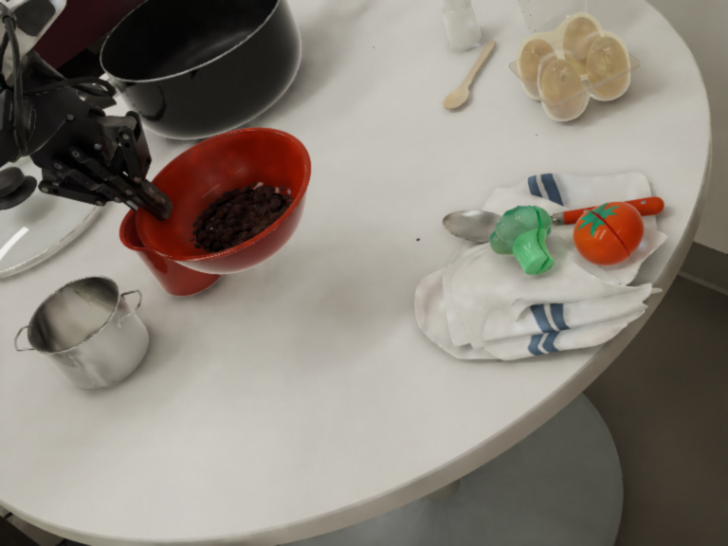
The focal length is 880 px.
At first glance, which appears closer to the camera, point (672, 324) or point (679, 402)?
point (679, 402)

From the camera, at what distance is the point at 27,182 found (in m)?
1.08

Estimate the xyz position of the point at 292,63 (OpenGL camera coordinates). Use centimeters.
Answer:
(-8.8, 25.8, -108.1)

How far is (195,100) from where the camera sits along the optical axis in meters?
1.03

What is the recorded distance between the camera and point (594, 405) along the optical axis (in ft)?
5.06

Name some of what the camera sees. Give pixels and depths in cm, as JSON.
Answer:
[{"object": "silver metal container", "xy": [115, 344], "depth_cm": 82.1}, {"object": "spoon", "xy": [470, 220], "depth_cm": 82.3}, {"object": "red bowl", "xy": [193, 190], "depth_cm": 81.6}]

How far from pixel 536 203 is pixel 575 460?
768 mm

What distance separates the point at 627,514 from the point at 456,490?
10.88 inches

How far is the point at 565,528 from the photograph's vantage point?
4.527 ft

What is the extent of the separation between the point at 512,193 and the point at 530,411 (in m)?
0.24

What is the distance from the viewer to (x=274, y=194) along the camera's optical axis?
0.81 m

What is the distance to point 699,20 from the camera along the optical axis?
1.24 metres

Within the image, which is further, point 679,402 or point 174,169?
point 679,402

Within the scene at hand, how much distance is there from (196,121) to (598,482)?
33.87 inches

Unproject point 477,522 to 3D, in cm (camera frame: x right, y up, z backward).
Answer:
(18.4, -40.6, -142.7)

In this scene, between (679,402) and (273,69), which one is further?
(679,402)

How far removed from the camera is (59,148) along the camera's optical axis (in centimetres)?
72.7

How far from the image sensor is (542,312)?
0.73 metres
